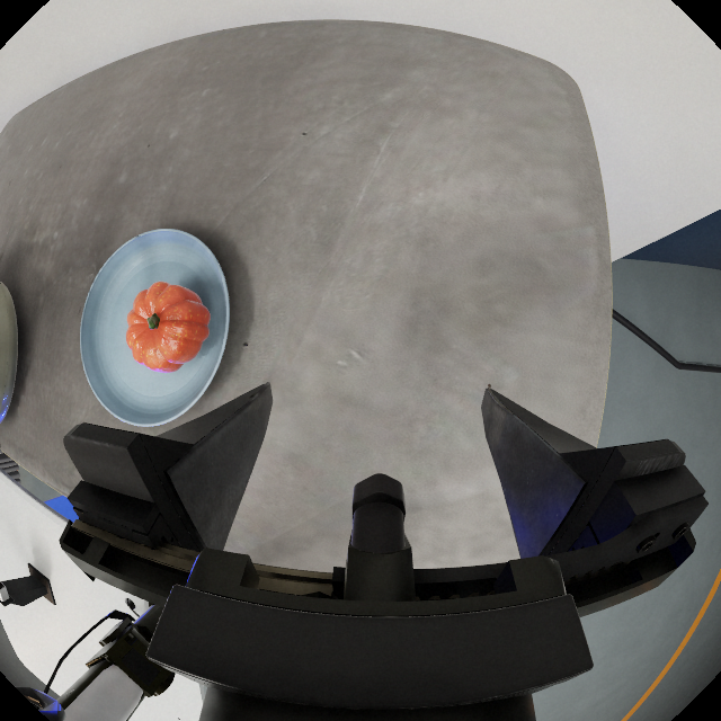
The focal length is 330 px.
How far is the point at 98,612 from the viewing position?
0.272m

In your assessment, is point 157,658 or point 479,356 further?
point 479,356

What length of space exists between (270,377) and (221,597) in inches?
10.49

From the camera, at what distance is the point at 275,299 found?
292 millimetres

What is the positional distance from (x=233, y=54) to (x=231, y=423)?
21.46 inches

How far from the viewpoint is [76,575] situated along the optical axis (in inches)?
10.91

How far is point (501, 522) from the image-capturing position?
0.278 metres

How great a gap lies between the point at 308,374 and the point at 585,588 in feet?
0.856

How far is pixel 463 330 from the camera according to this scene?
0.287 m

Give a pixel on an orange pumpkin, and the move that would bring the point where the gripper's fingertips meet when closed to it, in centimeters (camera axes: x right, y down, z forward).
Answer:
[178, 317], offset (-15.3, -5.0, 10.0)

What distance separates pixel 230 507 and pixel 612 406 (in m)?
1.387

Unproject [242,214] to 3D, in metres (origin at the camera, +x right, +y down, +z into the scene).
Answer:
(-0.120, -0.149, 0.297)

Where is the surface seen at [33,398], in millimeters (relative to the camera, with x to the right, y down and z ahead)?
(-462, 53, 296)

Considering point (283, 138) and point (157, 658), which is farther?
point (283, 138)

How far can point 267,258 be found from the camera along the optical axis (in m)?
0.294

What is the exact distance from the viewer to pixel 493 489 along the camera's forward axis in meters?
0.280

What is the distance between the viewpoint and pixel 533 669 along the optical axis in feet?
0.070

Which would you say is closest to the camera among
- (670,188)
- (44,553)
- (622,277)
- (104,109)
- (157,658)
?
(157,658)
